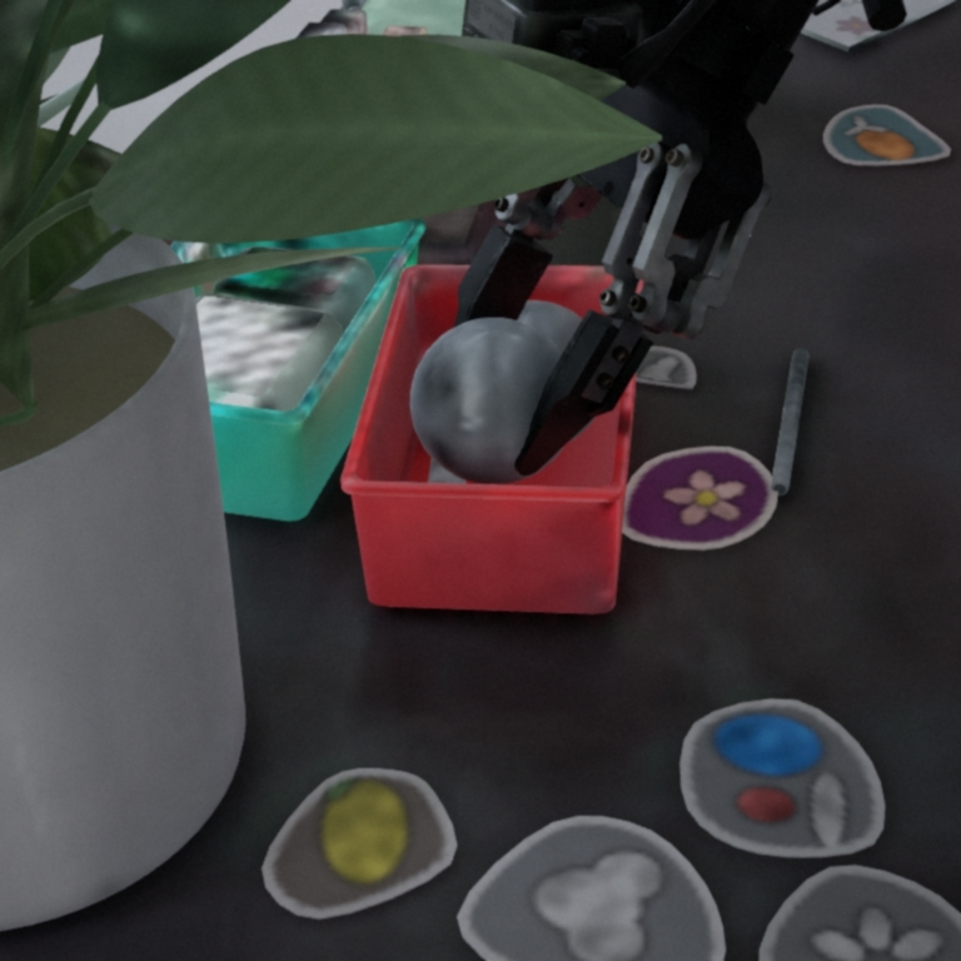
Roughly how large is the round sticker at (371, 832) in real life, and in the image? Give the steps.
Physical size ≈ 5.9 cm
Edges: (265, 886), (438, 799)
Size in the image = √((438 - 265)² + (886 - 799)²) = 194 px
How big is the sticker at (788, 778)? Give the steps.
Physical size ≈ 5.9 cm
Edges: (680, 778), (878, 778)
Size in the image = 878 - 680 = 198 px
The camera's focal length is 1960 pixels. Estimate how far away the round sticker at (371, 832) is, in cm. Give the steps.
Distance from the camera = focal length × physical size / size in the image = 1960 × 5.9 / 194 = 59.6 cm
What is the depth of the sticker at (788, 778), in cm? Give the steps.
Distance from the camera = focal length × physical size / size in the image = 1960 × 5.9 / 198 = 58.4 cm
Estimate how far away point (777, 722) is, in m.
0.61
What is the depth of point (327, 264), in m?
0.78
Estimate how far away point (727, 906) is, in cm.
55.7
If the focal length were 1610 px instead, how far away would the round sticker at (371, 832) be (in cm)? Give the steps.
Distance from the camera = focal length × physical size / size in the image = 1610 × 5.9 / 194 = 49.0 cm
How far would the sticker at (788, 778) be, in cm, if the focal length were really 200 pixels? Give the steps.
Distance from the camera = focal length × physical size / size in the image = 200 × 5.9 / 198 = 6.0 cm
